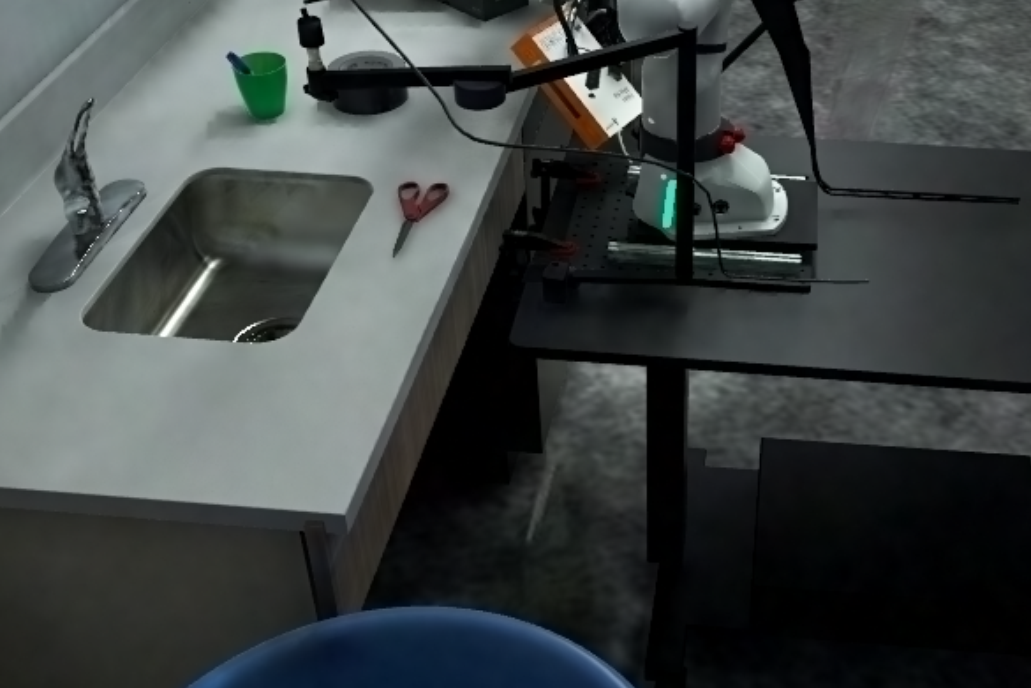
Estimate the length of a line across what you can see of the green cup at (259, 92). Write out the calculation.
Actual size ≈ 10.2 cm
Opposite edges: (259, 53), (259, 119)
Size in pixels = 119 - 53 = 66 px
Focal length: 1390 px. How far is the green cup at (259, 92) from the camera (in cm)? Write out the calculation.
Depth = focal length * actual size / size in pixels = 1390 * 10.2 / 66 = 214.8 cm
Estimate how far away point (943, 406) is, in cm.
286.3
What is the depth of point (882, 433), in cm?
279.5
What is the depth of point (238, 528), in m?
1.431
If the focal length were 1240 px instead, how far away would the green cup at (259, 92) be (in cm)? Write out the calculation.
Depth = focal length * actual size / size in pixels = 1240 * 10.2 / 66 = 191.6 cm
